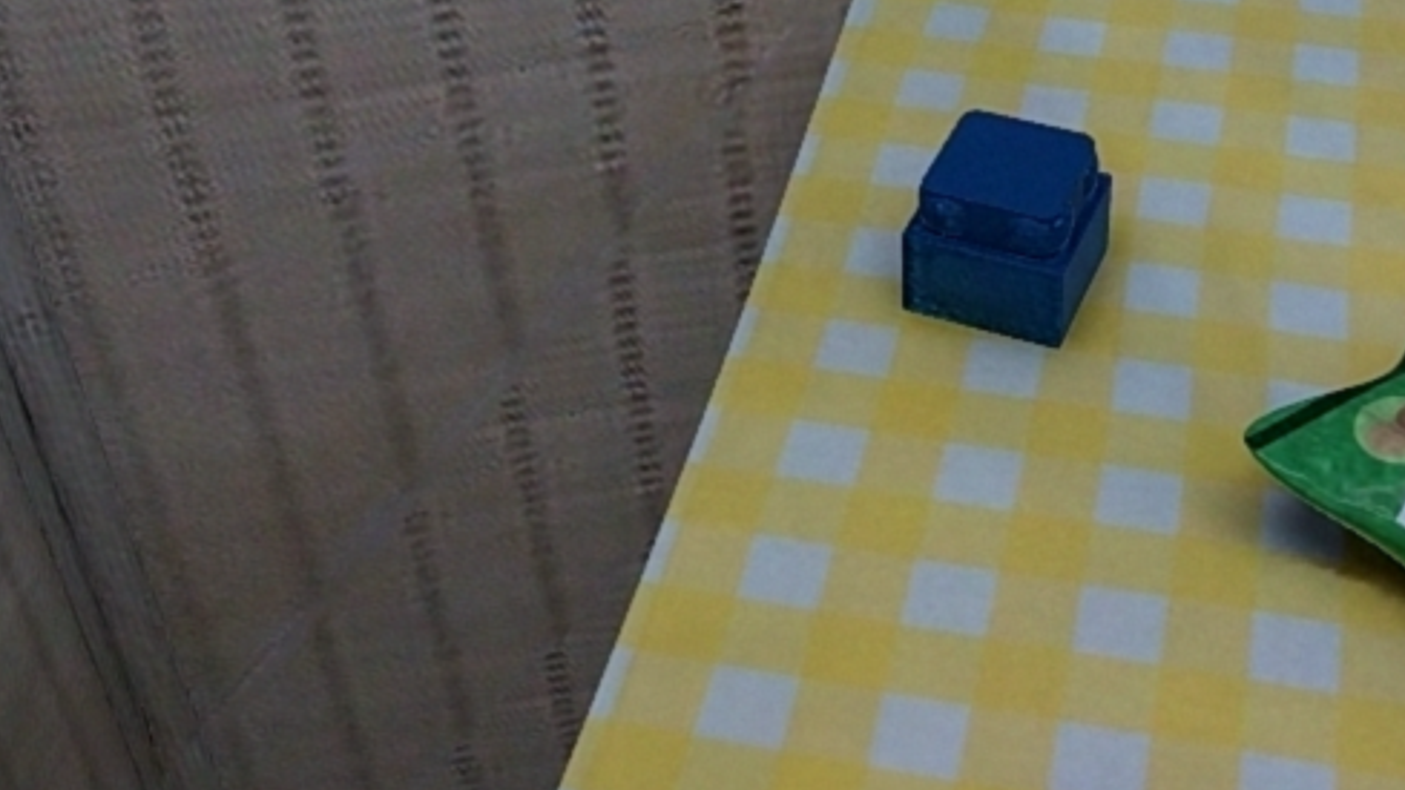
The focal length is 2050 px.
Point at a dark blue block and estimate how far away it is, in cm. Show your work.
Pixel: (1021, 231)
Edge pixels: (983, 330), (1034, 123)
Span in pixels = √((1034 - 983)² + (330 - 123)²) = 213 px
Physical span ≈ 8.1 cm
Distance from the camera = focal length · physical span / span in pixels = 2050 · 8.1 / 213 = 78.0 cm
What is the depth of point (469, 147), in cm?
104.0
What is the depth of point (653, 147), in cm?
105.9
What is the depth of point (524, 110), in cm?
103.3
